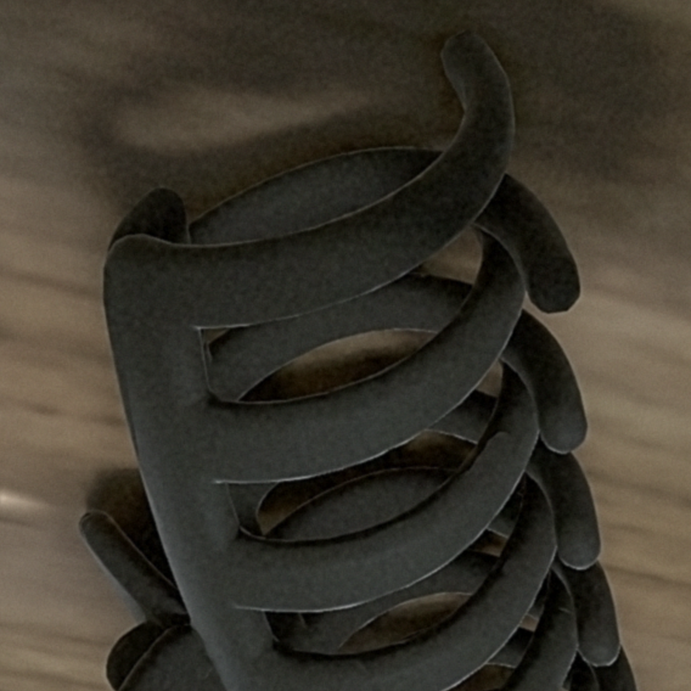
(1) how far away is pixel <285, 342> from the camera in this shot
[mm] Number only.
Solution: 113
(2) Let me know the depth of pixel <460, 509>. [mm] Number only.
Solution: 96
(3) What depth would a depth sensor at the camera report for pixel <662, 482>, in mm? Number only.
Solution: 134
(4) Identify whichever of pixel <57, 406> and pixel <512, 224> lies farther from the camera.
Solution: pixel <57, 406>
(5) Depth reading at pixel <420, 106>, in mm? Number only.
Solution: 108
(6) the camera and pixel <95, 674> less than 380mm apart? Reply YES or NO.
Solution: YES.
